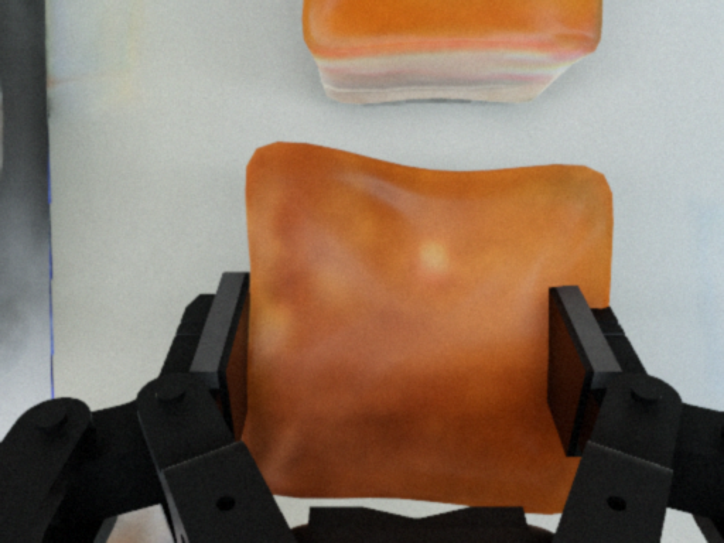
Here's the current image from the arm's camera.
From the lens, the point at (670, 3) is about 235 mm away.
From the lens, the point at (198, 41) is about 239 mm away.
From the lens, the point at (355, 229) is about 146 mm away.
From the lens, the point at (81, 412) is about 112 mm away.
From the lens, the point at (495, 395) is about 146 mm away.
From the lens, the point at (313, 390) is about 146 mm away.
